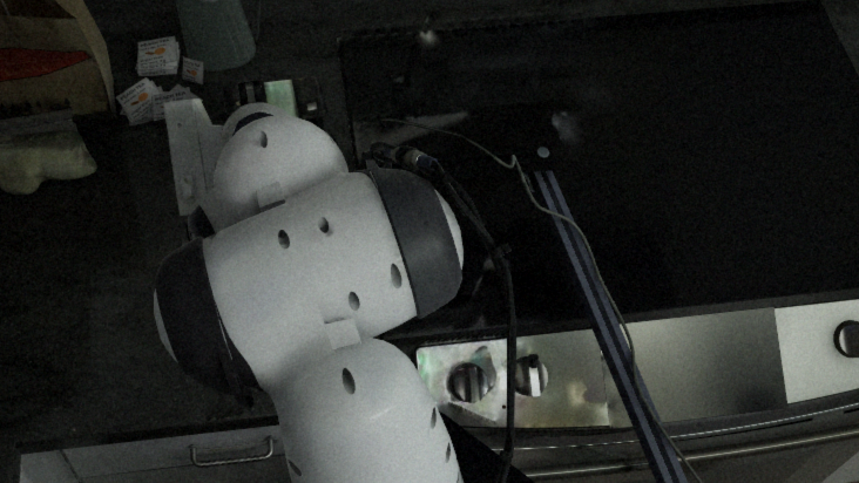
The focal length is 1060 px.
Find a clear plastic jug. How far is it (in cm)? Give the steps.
Location: (231, 33)
Endpoints: (182, 33), (260, 15)
Span in the image = √((260 - 182)² + (33 - 15)²) = 80 px
True span ≈ 11.5 cm
Distance = focal length × true span / span in the image = 1060 × 11.5 / 80 = 152.4 cm
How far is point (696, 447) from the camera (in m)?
1.457
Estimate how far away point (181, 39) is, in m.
1.634
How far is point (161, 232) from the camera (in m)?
1.435
